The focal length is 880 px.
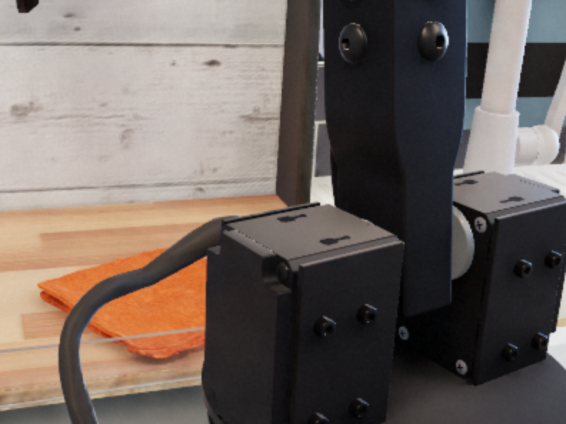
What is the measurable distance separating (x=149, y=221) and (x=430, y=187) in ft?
1.468

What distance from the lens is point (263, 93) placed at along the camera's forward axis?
0.675 m

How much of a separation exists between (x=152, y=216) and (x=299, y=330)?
1.549ft

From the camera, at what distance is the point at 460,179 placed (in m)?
0.242

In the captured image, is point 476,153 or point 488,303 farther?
point 476,153

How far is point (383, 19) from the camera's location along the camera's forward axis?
0.634ft

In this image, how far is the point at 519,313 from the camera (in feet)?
0.757

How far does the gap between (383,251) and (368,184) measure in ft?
0.081

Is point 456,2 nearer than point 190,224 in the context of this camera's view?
Yes

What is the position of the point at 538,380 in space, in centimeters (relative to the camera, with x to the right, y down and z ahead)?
(6.8, 4.5, 23.4)

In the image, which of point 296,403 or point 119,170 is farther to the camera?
point 119,170

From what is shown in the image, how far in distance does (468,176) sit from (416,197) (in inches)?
1.92

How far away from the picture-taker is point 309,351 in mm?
189

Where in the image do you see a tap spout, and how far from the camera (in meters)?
[515, 24], 0.673 meters

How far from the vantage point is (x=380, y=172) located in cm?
20.7

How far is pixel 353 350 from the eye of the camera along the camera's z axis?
197 mm

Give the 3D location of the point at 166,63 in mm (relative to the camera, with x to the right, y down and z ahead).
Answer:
(-85, -109, 641)

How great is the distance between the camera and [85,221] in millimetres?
627
